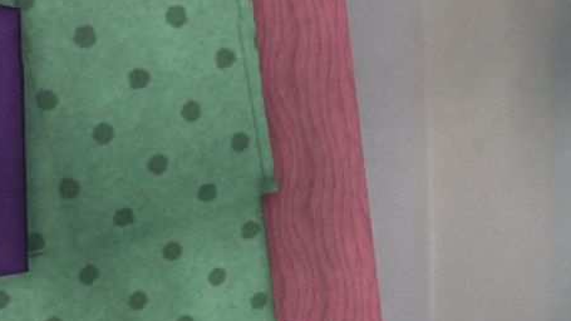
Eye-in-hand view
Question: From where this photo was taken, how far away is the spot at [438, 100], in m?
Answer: Around 0.412 m.

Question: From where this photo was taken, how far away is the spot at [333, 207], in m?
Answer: Around 0.293 m.

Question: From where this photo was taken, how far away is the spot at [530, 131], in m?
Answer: Around 0.452 m.

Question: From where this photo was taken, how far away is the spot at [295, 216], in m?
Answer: Around 0.286 m.

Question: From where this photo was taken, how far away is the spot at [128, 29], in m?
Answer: Around 0.223 m.

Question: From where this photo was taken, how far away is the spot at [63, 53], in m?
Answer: Around 0.215 m.

